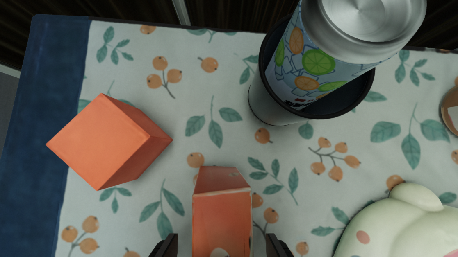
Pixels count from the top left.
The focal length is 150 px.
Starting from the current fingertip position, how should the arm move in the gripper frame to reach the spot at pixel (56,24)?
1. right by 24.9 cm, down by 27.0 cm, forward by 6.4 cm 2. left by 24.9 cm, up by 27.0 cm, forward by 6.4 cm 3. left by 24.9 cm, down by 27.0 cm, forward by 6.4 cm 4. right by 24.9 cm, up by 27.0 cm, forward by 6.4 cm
2
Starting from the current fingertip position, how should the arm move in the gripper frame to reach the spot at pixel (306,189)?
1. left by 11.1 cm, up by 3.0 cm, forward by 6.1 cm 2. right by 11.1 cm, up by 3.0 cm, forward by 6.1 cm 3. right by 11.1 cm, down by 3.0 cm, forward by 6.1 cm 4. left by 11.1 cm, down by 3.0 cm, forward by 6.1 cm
2
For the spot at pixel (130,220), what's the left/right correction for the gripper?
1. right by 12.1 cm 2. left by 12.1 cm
2
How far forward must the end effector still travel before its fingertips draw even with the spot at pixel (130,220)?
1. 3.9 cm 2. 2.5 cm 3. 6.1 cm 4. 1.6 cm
3
